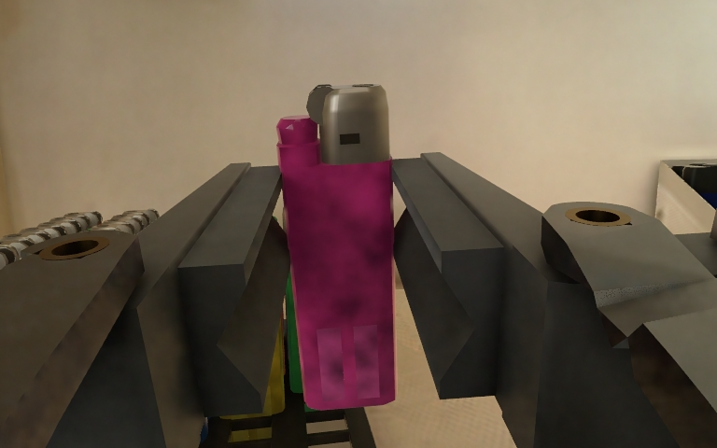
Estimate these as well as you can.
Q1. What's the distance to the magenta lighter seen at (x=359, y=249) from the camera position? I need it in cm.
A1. roughly 10.6 cm

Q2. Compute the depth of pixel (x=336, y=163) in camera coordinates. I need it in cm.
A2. roughly 10.0 cm

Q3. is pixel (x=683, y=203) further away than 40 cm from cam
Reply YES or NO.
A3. NO

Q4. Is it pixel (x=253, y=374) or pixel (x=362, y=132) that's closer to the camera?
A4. pixel (x=253, y=374)

